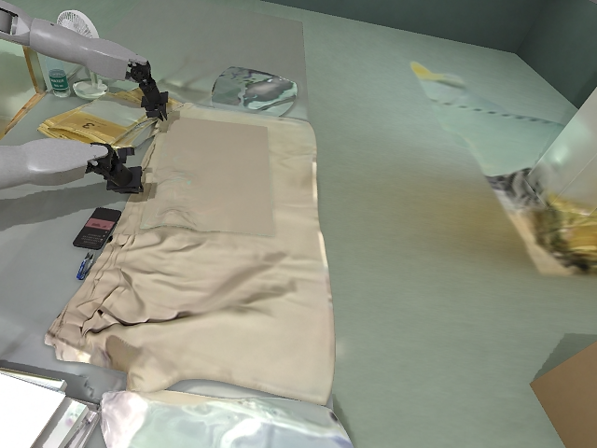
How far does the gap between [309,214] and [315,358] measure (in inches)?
21.33

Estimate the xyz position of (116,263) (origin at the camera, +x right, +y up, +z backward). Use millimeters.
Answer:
(-518, -113, -1045)

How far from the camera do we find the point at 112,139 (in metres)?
1.405

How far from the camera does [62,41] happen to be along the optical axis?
3.802 ft

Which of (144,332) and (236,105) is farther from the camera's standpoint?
(236,105)

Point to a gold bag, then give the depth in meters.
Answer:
(94, 116), 1.477 meters

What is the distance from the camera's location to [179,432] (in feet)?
2.601

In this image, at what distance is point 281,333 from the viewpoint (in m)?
0.982

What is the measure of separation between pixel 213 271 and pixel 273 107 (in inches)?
42.27

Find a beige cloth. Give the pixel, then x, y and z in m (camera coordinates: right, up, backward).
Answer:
[215,190], at (-0.294, 0.118, -1.311)

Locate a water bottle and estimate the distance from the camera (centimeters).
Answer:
(56, 72), 151.4 centimeters

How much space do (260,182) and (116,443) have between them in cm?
91.7

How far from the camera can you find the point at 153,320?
939mm

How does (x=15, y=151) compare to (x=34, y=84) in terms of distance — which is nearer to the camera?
(x=15, y=151)

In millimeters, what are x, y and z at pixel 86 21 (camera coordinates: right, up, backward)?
(-815, 780, -1415)

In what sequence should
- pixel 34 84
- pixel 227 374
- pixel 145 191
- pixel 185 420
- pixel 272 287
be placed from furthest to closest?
pixel 34 84
pixel 145 191
pixel 272 287
pixel 227 374
pixel 185 420

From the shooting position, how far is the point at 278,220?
128.2 cm

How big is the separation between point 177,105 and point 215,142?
1.046ft

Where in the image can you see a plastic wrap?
(236, 93)

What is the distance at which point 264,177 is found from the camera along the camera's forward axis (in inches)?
56.14

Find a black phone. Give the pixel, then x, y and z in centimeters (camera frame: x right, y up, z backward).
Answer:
(97, 225), at (-62.1, -0.4, -113.8)

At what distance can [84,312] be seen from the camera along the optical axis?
93.0 cm
